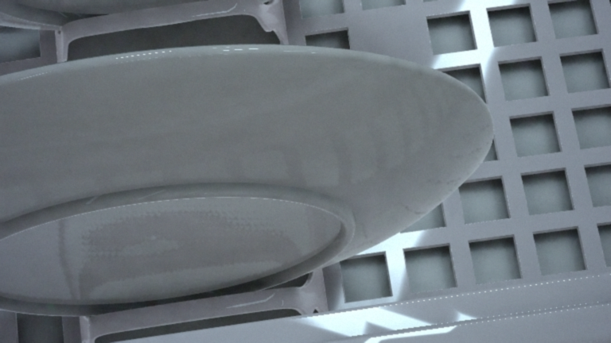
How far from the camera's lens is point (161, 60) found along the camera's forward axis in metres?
0.379

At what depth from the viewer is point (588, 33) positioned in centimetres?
58.1

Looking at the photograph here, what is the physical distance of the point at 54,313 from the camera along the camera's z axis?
49.2 centimetres

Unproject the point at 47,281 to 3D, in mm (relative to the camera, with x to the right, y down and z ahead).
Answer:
(-68, 29, 473)

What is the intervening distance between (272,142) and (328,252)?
0.263 ft

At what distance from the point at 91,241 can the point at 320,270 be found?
0.353ft

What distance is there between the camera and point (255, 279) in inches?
19.60

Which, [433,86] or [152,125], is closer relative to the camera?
[152,125]

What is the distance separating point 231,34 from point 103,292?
127mm

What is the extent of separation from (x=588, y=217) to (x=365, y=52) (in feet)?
0.558

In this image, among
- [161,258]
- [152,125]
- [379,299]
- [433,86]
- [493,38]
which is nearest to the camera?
[152,125]

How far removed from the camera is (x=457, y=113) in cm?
43.1

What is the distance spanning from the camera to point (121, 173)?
402 millimetres

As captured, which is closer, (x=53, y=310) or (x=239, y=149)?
(x=239, y=149)

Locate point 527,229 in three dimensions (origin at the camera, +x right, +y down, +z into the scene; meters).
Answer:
(0.067, 0.017, 0.546)

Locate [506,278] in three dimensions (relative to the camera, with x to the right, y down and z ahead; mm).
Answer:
(60, 32, 545)

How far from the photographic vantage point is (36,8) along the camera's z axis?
53.2cm

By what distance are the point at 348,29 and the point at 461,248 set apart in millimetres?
84

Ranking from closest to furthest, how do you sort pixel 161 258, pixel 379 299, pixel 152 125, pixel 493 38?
pixel 152 125 → pixel 161 258 → pixel 379 299 → pixel 493 38

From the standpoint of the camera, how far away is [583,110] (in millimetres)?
569

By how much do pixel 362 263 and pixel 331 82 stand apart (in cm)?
16.0

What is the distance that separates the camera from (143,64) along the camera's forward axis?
379 millimetres
